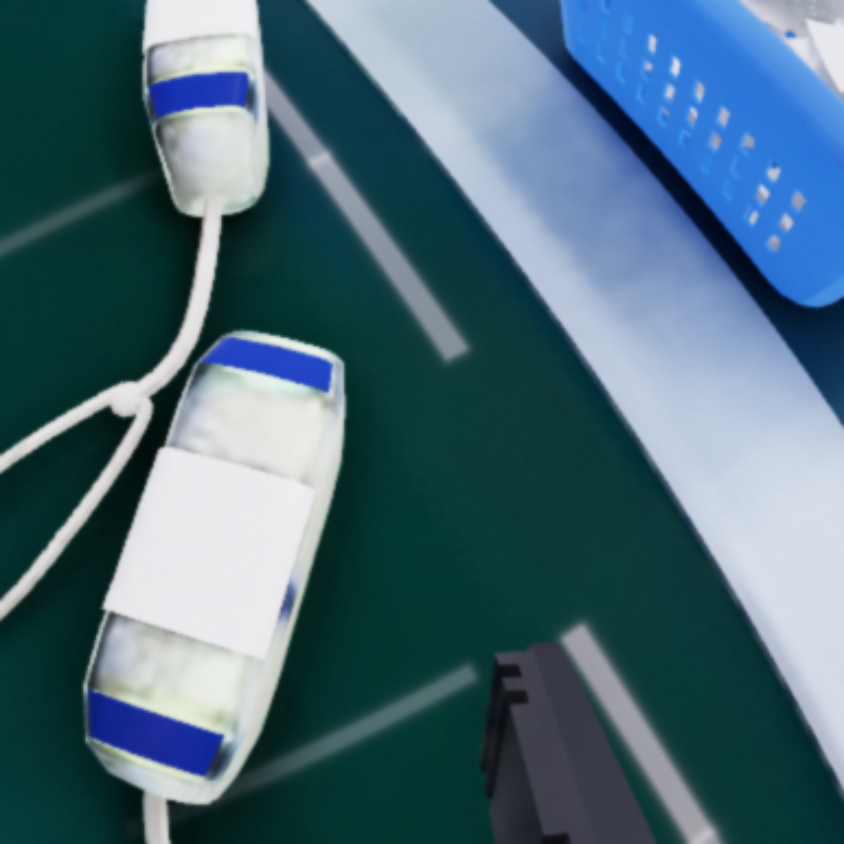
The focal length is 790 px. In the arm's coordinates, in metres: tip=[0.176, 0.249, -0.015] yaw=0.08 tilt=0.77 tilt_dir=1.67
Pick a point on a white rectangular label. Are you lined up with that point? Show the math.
White rectangular label: at (183, 573)
Going straight down, the gripper lands at: (285, 715)
Gap right in the picture ≈ -0.013 m
Gap up in the picture ≈ 0.021 m
Picture right, in the arm's axes = (cos(yaw), sin(yaw)) = (cos(0.08), sin(0.08)) = (0.997, 0.080)
Picture up, in the arm's axes = (-sin(yaw), cos(yaw)) = (-0.080, 0.997)
Move = gap right * picture right + gap up * picture up = -0.013 * (0.997, 0.080) + 0.021 * (-0.080, 0.997) = (-0.015, 0.020) m
Goal = tip + move = (0.176, 0.249) + (-0.015, 0.020) = (0.161, 0.269) m
Length of the move = sqrt((-0.015)^2 + 0.020^2) = 0.025 m
Lined up (within 0.02 m)? 0.025 >= 0.02, so no
